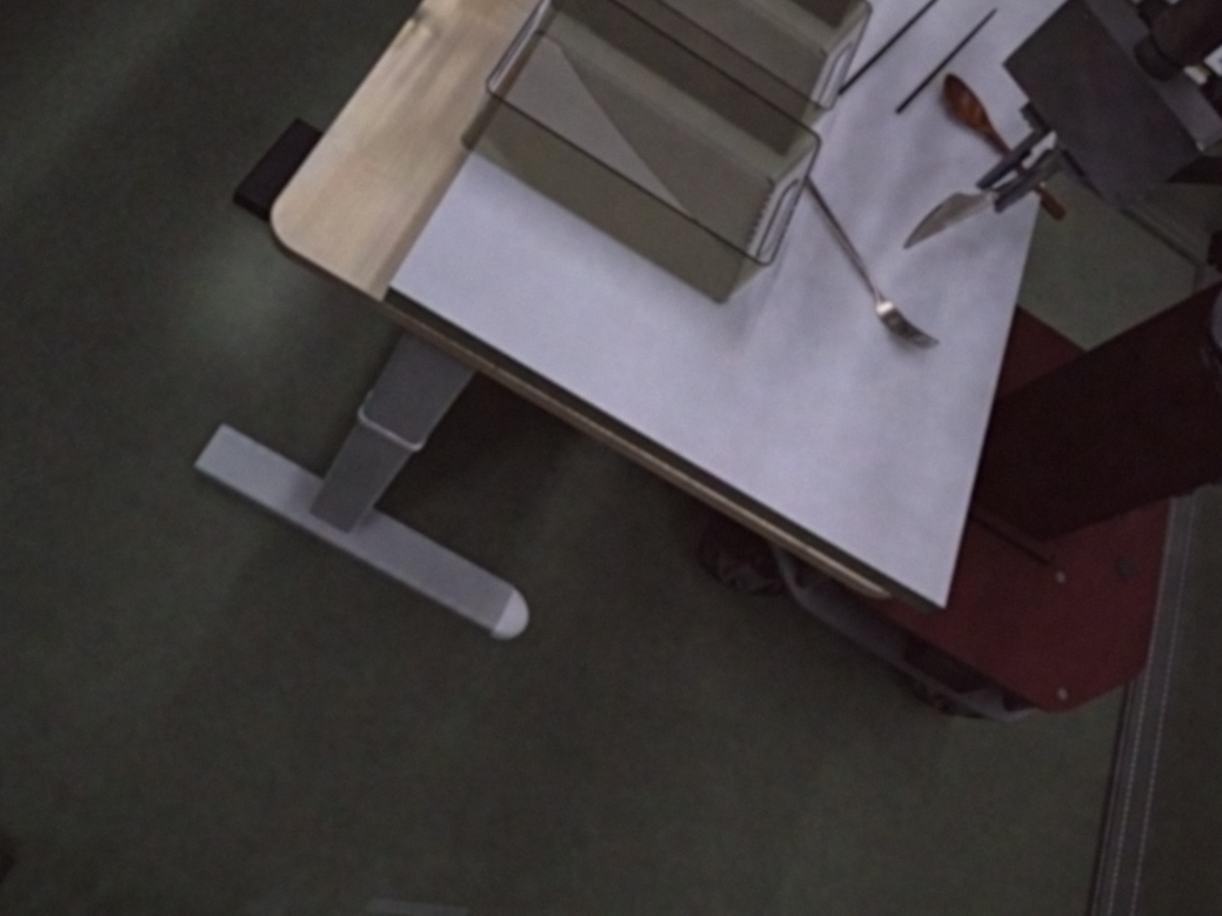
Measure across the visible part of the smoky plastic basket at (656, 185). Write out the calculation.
Actual size ≈ 17.3 cm
Opposite edges: (593, 229), (701, 56)
Size in the image = √((701 - 593)² + (229 - 56)²) = 204 px
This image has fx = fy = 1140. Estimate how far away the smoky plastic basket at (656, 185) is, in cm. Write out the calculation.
Depth = focal length × actual size / size in the image = 1140 × 17.3 / 204 = 96.7 cm
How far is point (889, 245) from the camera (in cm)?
104.9
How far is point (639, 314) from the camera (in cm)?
90.5
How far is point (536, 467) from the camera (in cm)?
152.6
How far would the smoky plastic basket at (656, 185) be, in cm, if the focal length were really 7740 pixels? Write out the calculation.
Depth = focal length × actual size / size in the image = 7740 × 17.3 / 204 = 656.4 cm
